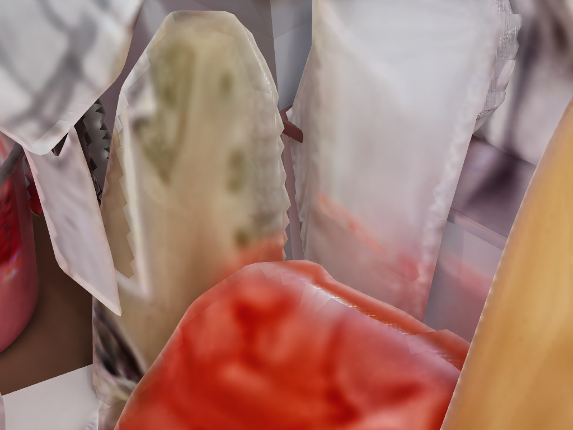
> is the surface at 479,419 further away than 20 inches from cam
No
> distance the surface at 479,419 and the surface at 158,200
Roughly 7.2 inches
> how far away is the surface at 130,415 from the camera in this shot
Roughly 14.5 inches
> What's the distance between the surface at 403,65 and the surface at 8,300?
Roughly 11.8 inches
> Depth to the surface at 248,277, please.
Roughly 13.9 inches
> What's the distance to the surface at 8,300 from the camera position?
Roughly 21.0 inches
> distance from camera to the surface at 158,200?
Roughly 15.4 inches
> Checking: how far is the surface at 149,406 from the surface at 130,415?
Roughly 0.4 inches
